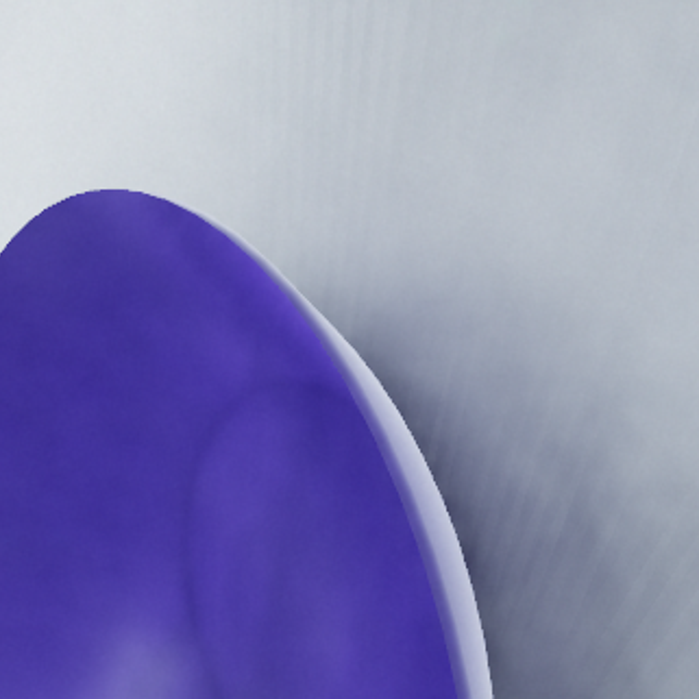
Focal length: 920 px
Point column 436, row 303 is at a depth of 212 mm.
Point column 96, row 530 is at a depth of 282 mm.
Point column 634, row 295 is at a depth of 173 mm.
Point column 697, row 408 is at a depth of 166 mm.
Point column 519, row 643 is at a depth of 203 mm.
